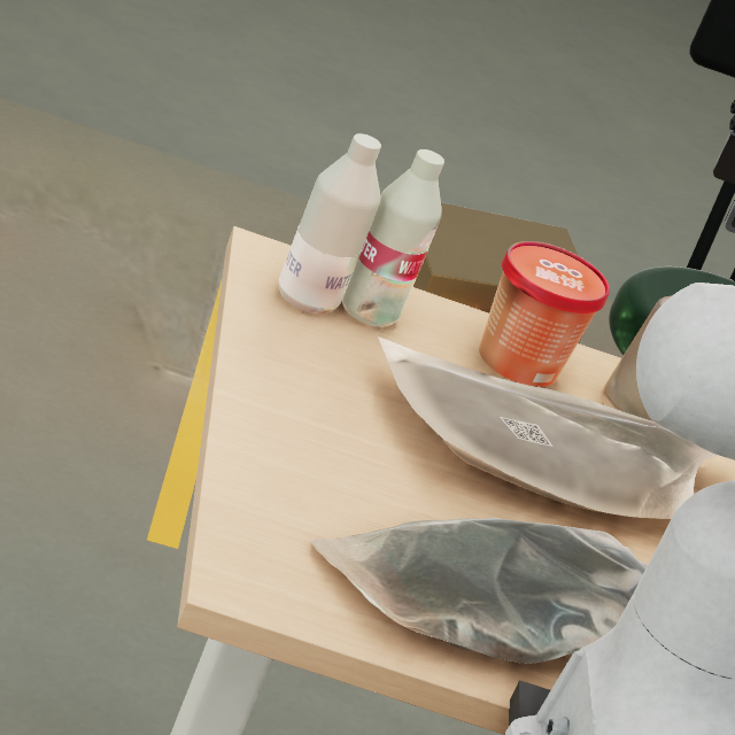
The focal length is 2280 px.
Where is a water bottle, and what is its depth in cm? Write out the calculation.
Location: (329, 236)
Edges: (302, 309), (358, 165)
Apparent size = sqrt((358 - 302)**2 + (309 - 165)**2) = 155 px
True size ~ 14.6 cm
Depth = focal length * true size / apparent size = 2280 * 14.6 / 155 = 214.8 cm
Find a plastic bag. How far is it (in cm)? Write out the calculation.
Location: (647, 474)
Edges: (401, 393), (693, 490)
Apparent size = sqrt((693 - 401)**2 + (490 - 393)**2) = 308 px
True size ~ 26.5 cm
Depth = focal length * true size / apparent size = 2280 * 26.5 / 308 = 196.2 cm
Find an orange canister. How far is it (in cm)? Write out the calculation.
Location: (513, 326)
Edges: (488, 317), (571, 354)
Apparent size = sqrt((571 - 488)**2 + (354 - 317)**2) = 91 px
True size ~ 8.4 cm
Depth = focal length * true size / apparent size = 2280 * 8.4 / 91 = 210.5 cm
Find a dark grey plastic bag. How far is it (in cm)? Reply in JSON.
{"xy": [490, 562], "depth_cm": 176.0}
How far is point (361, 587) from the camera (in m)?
1.708
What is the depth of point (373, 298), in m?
2.072
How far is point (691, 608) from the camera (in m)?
1.505
